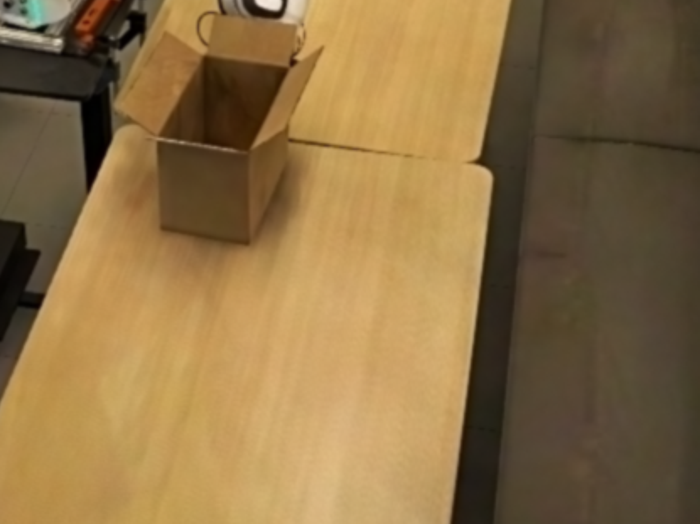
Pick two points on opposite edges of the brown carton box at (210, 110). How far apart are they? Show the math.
Real size ≈ 52.7 cm
Edge pixels: (171, 232), (241, 17)
Size in pixels = √((241 - 171)² + (232 - 17)²) = 226 px
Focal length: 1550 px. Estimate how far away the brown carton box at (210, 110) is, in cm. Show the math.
Depth = focal length × real size / size in pixels = 1550 × 52.7 / 226 = 361.4 cm
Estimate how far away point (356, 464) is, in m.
2.974
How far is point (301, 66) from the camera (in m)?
3.464
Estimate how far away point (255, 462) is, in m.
2.988
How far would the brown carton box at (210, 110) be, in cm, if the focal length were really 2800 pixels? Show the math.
Depth = focal length × real size / size in pixels = 2800 × 52.7 / 226 = 652.9 cm
